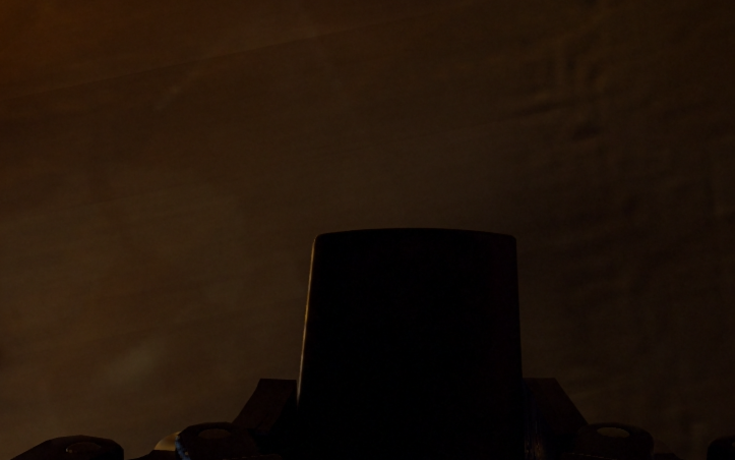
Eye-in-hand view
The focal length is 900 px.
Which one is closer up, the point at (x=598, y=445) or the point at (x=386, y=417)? the point at (x=598, y=445)
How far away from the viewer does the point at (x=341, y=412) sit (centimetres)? ~17.9 cm
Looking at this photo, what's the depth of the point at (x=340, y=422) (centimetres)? ~17.7 cm
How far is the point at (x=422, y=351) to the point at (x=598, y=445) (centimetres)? ~5.7 cm
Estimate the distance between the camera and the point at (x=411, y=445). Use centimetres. ~17.3 cm
